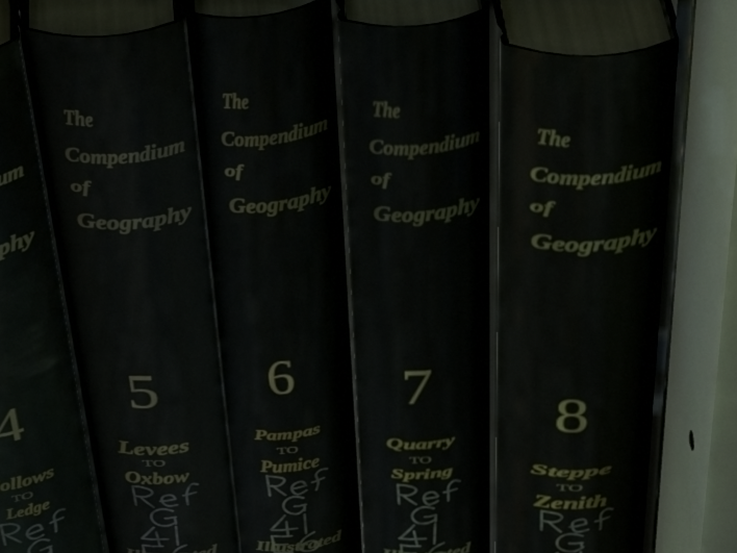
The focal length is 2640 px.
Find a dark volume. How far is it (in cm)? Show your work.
Location: (278, 173)
Opposite edges: (216, 312), (348, 303)
Span in pixels = √((348 − 216)² + (312 − 303)²) = 132 px
Physical span ≈ 4.6 cm
Distance = focal length × physical span ÷ span in pixels = 2640 × 4.6 ÷ 132 = 92.0 cm
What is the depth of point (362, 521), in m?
0.97
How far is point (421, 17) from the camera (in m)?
0.82
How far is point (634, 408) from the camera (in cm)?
91.3
